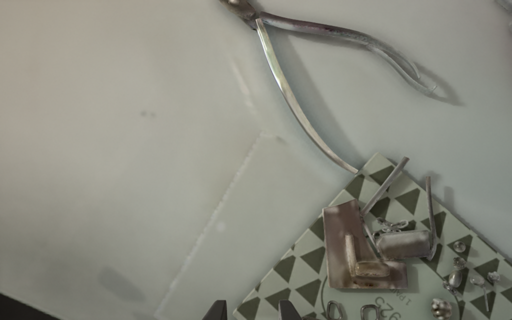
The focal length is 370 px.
- the beaded charm near 453,279 side-to-side offset from the fingertips (metres; count left as positive): -0.082
- the nippers near 248,12 side-to-side offset from the fingertips (metres; count left as positive): 0.003
- the bumpy bead near 440,312 side-to-side offset from the fingertips (metres; use signs: + is left): -0.075
- end effector approach distance the bumpy bead near 440,312 (metres): 0.033
- forward end effector travel left to the nippers near 248,12 (metres): 0.093
- the nippers near 248,12 height off gripper centerline, wrist view (metres; count down as positive): -0.082
